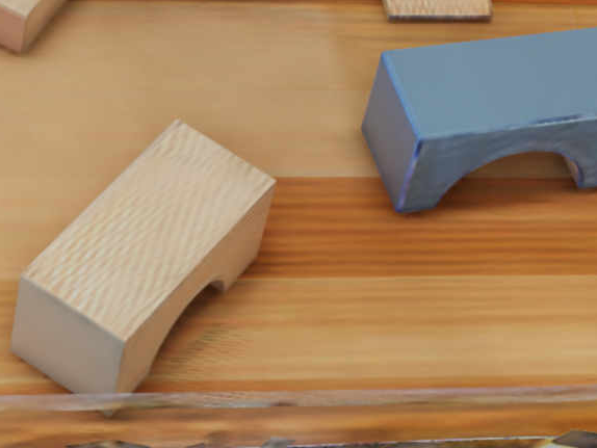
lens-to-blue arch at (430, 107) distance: 0.59 m
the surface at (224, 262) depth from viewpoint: 0.56 m
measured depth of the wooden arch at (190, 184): 0.56 m
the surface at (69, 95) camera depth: 0.61 m
